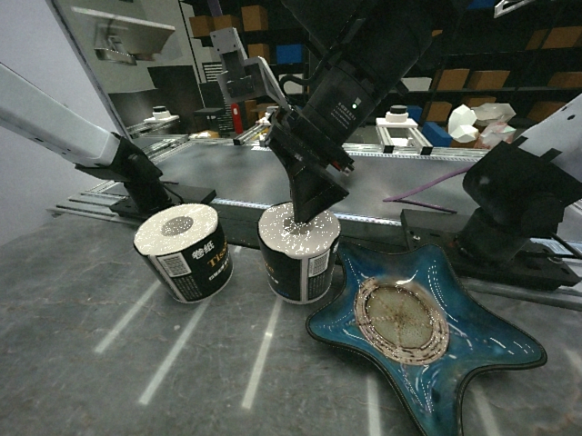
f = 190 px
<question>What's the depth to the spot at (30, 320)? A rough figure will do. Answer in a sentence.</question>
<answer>The spot at (30, 320) sits 27 centimeters from the camera.</answer>
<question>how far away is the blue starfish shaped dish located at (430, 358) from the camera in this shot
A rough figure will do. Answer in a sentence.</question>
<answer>The distance between the lens and the blue starfish shaped dish located at (430, 358) is 21 centimeters.</answer>
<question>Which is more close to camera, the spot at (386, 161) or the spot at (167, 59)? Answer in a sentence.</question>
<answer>When the spot at (386, 161) and the spot at (167, 59) are compared by distance to the camera, the closer is the spot at (386, 161).</answer>
